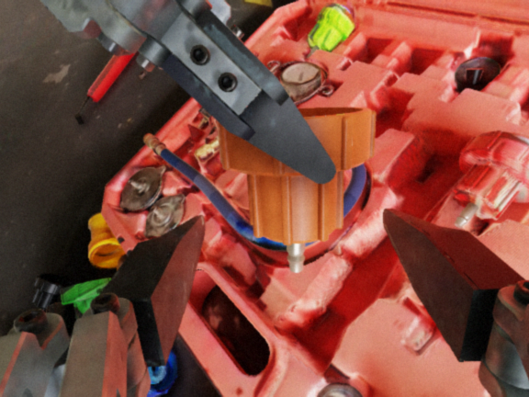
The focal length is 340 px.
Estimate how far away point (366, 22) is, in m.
0.46
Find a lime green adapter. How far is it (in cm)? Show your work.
Pixel: (340, 28)
Edge pixels: (309, 56), (346, 7)
Size in pixels = √((346 − 309)² + (56 − 7)²) = 61 px
Actual size ≈ 8.2 cm
Depth = focal length × actual size / size in pixels = 340 × 8.2 / 61 = 45.7 cm
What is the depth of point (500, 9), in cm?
34.3
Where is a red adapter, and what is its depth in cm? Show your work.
Pixel: (485, 195)
Edge pixels: (493, 131), (508, 204)
Size in pixels = √((508 − 493)² + (204 − 131)²) = 75 px
Actual size ≈ 6.0 cm
Depth = focal length × actual size / size in pixels = 340 × 6.0 / 75 = 27.2 cm
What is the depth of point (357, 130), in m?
0.12
